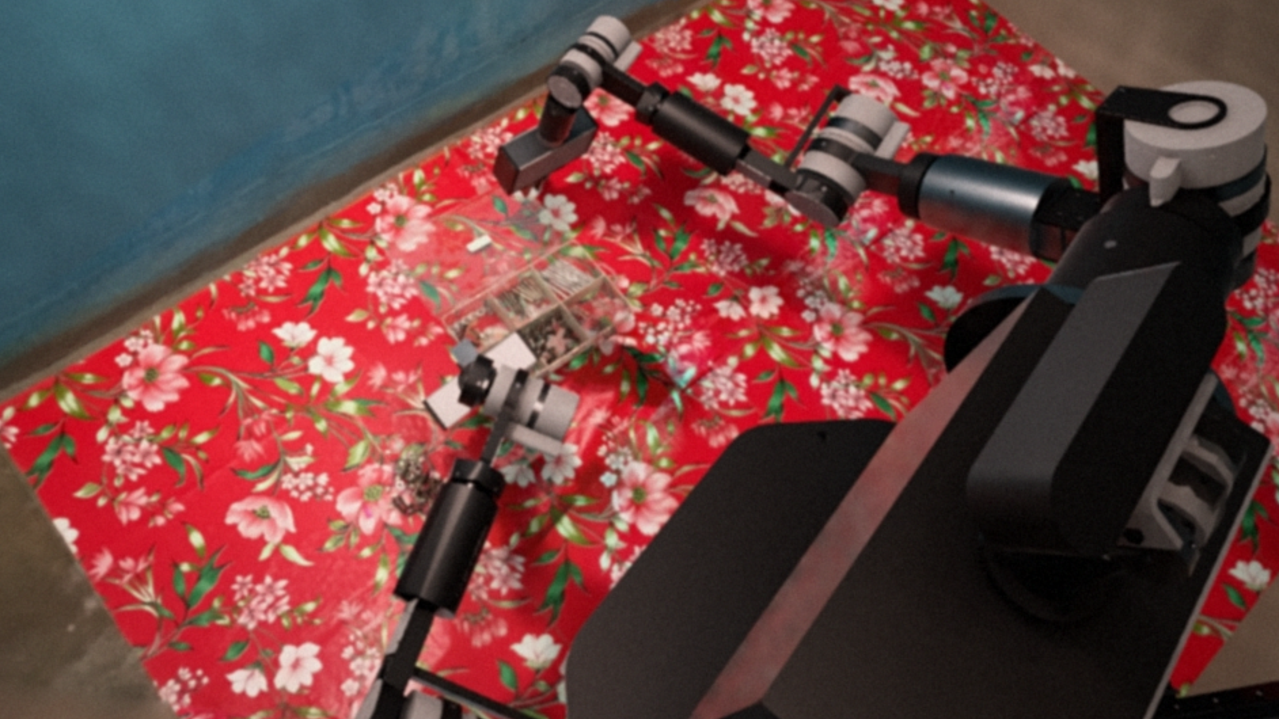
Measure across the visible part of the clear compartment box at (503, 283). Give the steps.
Real size ~ 23.8 cm
Edges: (445, 329), (568, 233)
Size in the image = sqrt((568 - 445)**2 + (329 - 233)**2) = 156 px
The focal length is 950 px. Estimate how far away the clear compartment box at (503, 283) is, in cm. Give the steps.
Depth = focal length * real size / size in the image = 950 * 23.8 / 156 = 144.9 cm
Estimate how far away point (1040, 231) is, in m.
0.93
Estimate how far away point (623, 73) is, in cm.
117.0
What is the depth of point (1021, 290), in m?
0.68
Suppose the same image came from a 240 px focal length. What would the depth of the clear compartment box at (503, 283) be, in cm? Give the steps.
Depth = focal length * real size / size in the image = 240 * 23.8 / 156 = 36.6 cm
